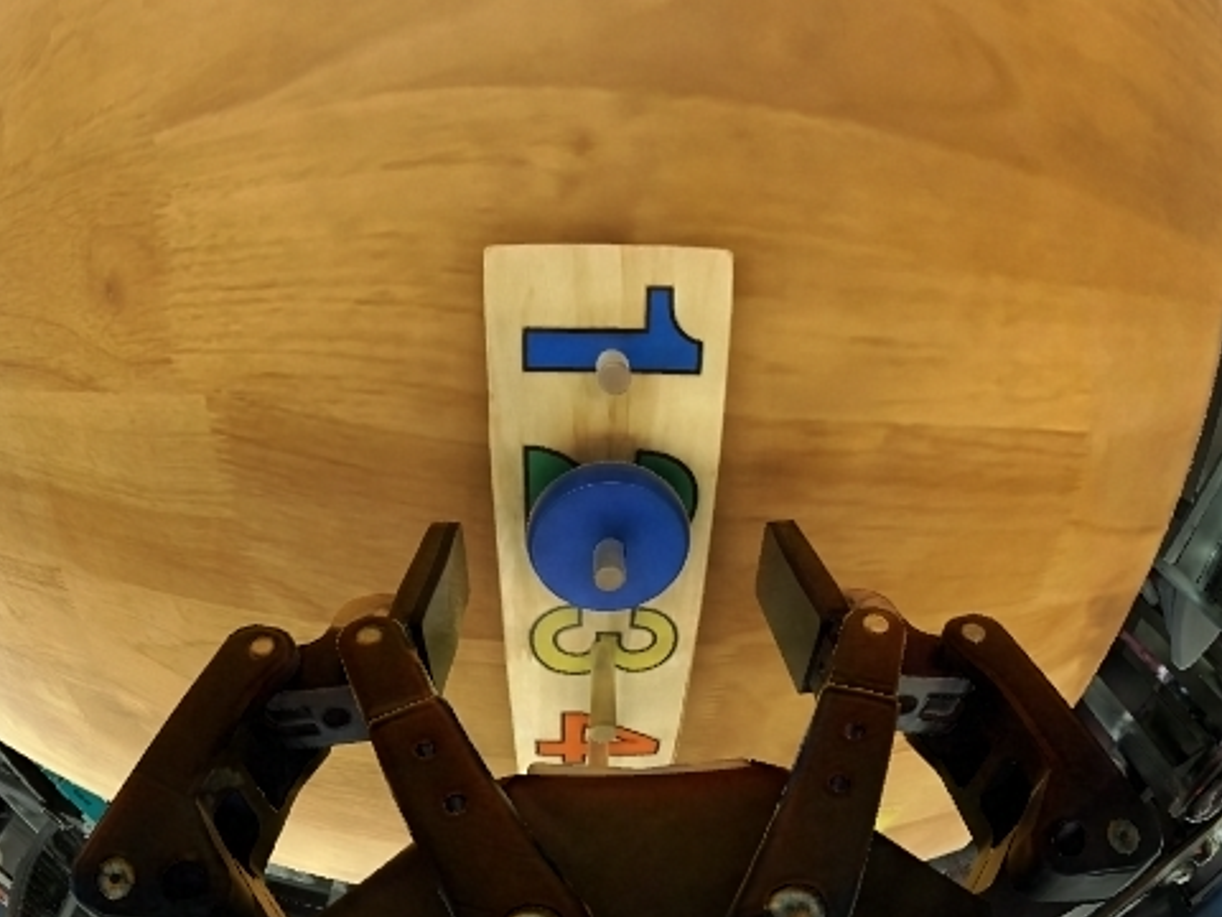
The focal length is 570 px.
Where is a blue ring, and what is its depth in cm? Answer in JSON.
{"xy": [551, 546], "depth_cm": 12.7}
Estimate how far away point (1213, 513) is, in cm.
48.5
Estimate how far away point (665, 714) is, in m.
0.16
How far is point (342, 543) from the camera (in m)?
0.15
